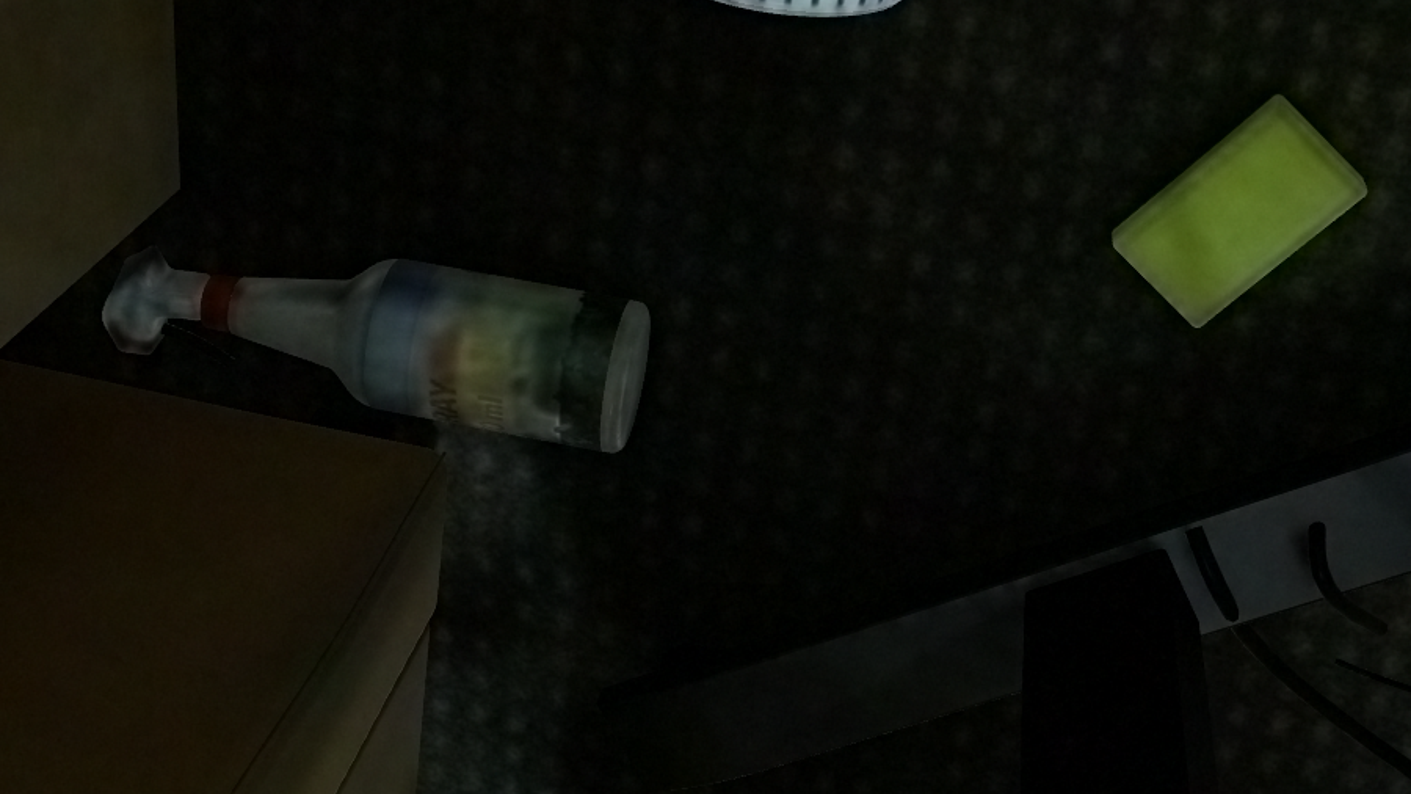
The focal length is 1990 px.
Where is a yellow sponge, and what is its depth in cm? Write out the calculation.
Location: (1196, 231)
Endpoints: (1151, 285), (1326, 139)
Apparent size = sqrt((1326 - 1151)^2 + (285 - 139)^2) = 228 px
True size ≈ 11.5 cm
Depth = focal length * true size / apparent size = 1990 * 11.5 / 228 = 100.4 cm
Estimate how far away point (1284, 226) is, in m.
1.019
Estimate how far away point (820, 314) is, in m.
1.111
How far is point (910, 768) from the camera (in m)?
1.218
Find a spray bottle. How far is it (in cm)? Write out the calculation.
Location: (529, 375)
Endpoints: (114, 283), (644, 380)
Apparent size = sqrt((644 - 114)^2 + (380 - 283)^2) = 539 px
True size ≈ 30.8 cm
Depth = focal length * true size / apparent size = 1990 * 30.8 / 539 = 113.7 cm
